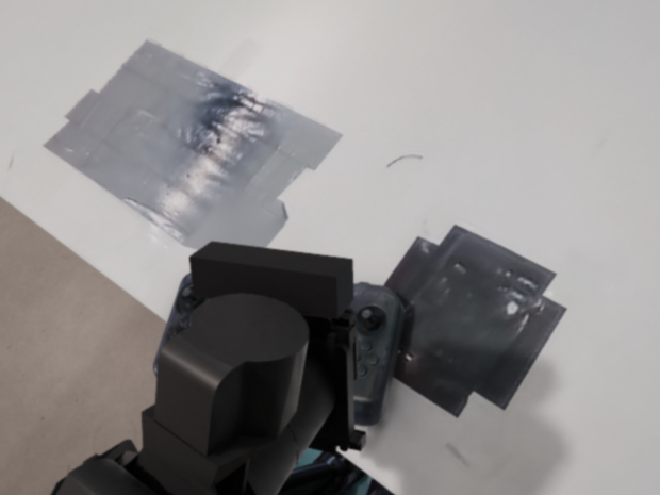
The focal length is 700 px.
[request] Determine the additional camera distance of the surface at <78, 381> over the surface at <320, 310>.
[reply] 47.6 in.
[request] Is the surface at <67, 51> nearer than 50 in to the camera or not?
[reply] Yep.
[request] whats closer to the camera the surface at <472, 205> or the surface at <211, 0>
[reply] The surface at <472, 205>.
